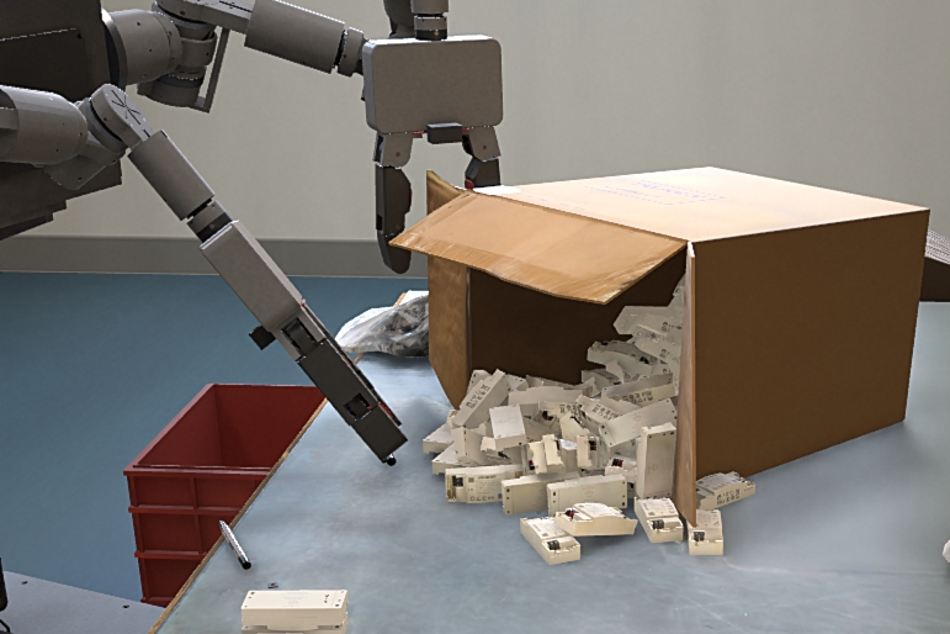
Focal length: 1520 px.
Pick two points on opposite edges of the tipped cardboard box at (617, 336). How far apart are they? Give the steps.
Real size ≈ 64.9 cm
Opposite edges: (429, 313), (910, 372)
Size in the image = √((910 - 429)² + (372 - 313)²) = 485 px
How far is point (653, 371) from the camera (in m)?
2.08
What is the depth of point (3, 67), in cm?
169.5
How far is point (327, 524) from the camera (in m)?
1.73
